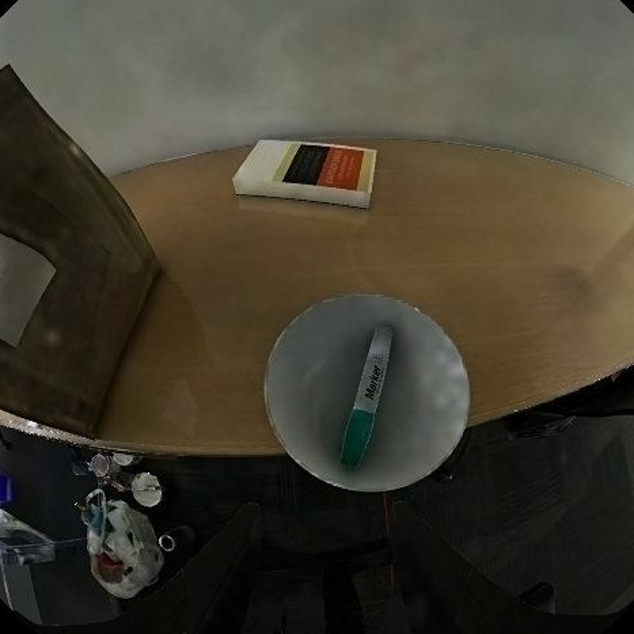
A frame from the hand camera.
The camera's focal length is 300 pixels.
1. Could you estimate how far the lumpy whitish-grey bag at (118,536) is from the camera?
67.9cm
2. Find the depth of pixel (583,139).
46.9cm
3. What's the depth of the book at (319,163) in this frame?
42.5cm
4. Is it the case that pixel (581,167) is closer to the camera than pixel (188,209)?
no
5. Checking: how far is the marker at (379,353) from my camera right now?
26.9cm
